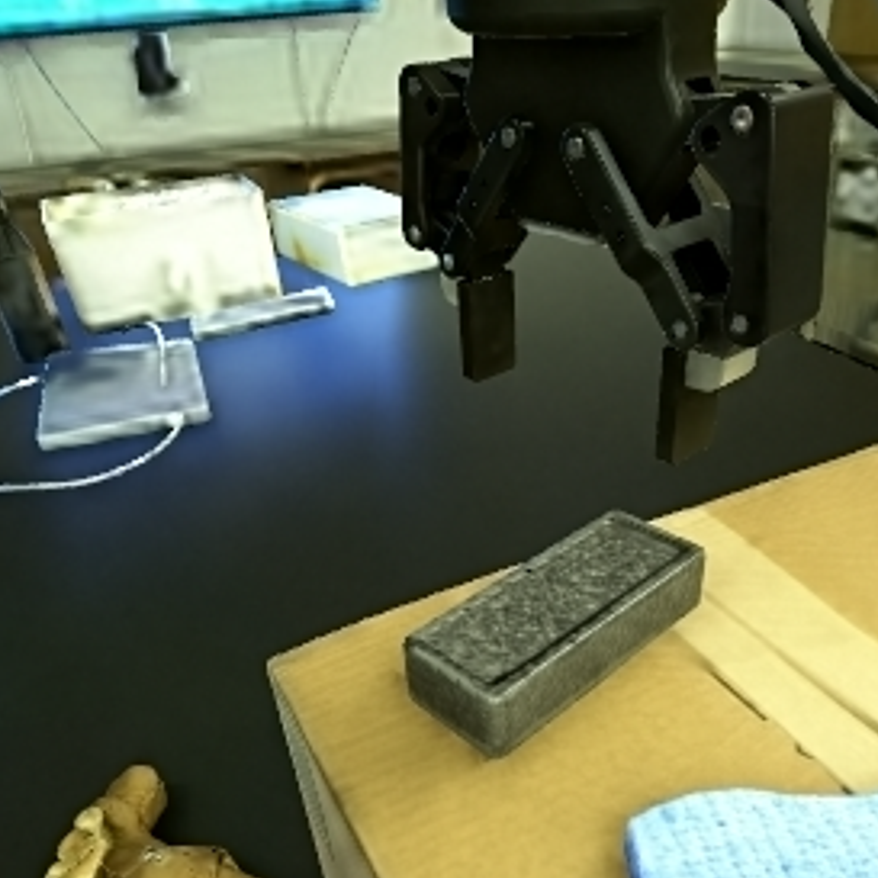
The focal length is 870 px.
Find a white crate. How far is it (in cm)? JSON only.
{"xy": [184, 233], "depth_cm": 152.1}
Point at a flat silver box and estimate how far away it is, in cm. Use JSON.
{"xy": [85, 387], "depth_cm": 128.1}
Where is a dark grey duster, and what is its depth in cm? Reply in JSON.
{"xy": [541, 606], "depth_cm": 33.6}
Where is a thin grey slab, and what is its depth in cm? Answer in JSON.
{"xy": [313, 297], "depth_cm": 161.5}
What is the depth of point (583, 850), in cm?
27.8
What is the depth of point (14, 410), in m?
1.28
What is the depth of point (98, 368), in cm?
134.5
